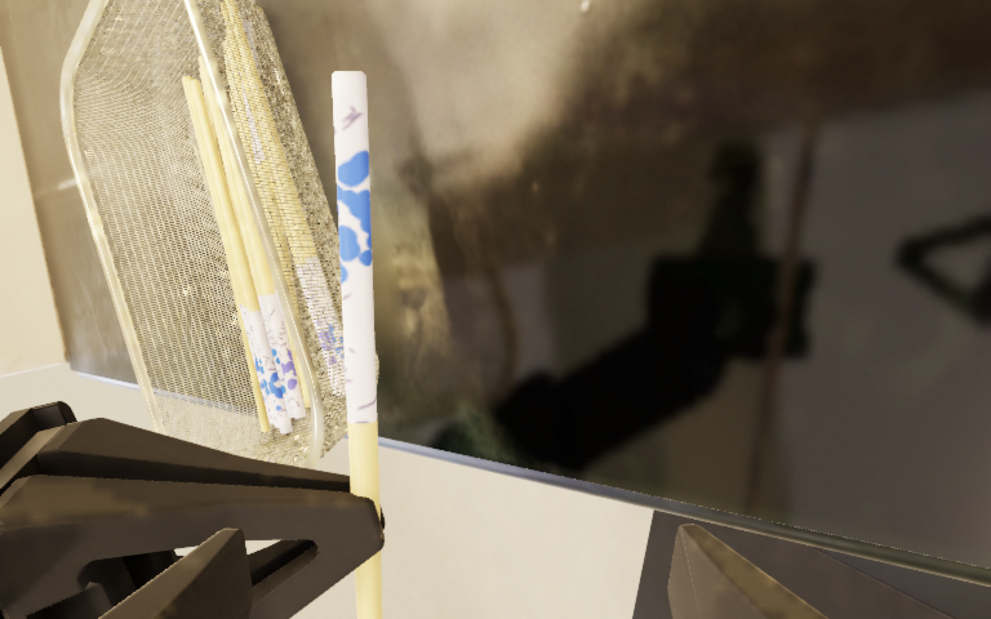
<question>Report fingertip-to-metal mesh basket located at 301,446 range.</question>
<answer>My estimate: 12.1 inches.</answer>
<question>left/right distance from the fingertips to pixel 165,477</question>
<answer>2.9 inches left, roughly.</answer>
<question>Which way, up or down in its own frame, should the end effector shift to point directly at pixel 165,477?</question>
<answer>You'd move down.</answer>
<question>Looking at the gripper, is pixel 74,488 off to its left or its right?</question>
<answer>Hmm, left.</answer>
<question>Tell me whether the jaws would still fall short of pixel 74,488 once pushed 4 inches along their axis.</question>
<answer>No</answer>
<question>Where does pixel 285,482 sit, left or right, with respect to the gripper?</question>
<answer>The answer is left.</answer>
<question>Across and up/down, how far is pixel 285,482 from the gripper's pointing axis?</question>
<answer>Shift 1.7 inches left and 1.2 inches down.</answer>
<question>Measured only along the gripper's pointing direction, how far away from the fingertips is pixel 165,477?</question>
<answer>Approx. 2.3 inches.</answer>
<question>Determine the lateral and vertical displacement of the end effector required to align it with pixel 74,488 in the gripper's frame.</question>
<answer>It's 3.4 inches left and 0.8 inches down.</answer>
